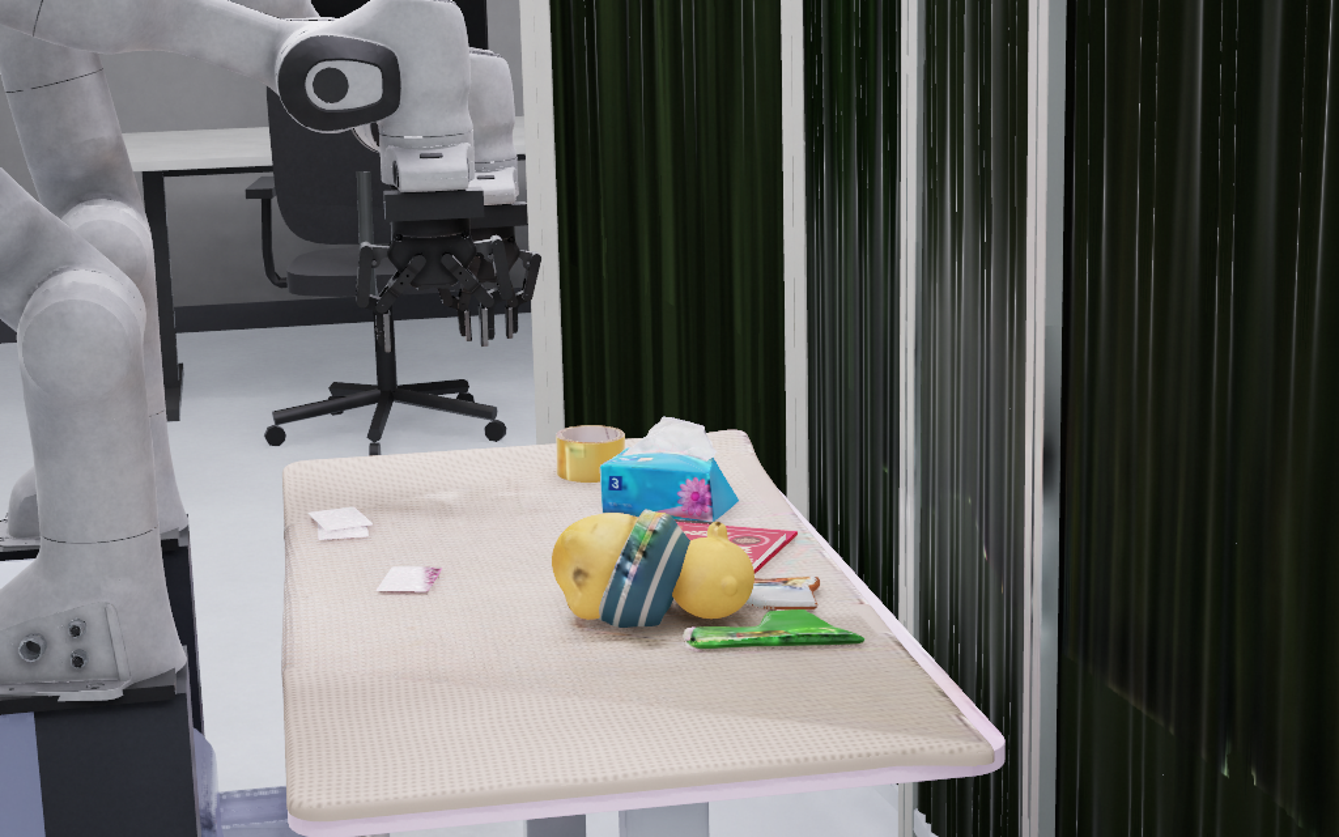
how far apart the yellow plush toy near (664,568) and the green snack packet near (772,634)
[metres] Return JSON.
=> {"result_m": 0.13}
The yellow plush toy near (664,568): how wide in metres? Return JSON.
=> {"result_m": 0.12}
how long the yellow plush toy near (664,568) is in metres? Return JSON.
=> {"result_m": 0.20}
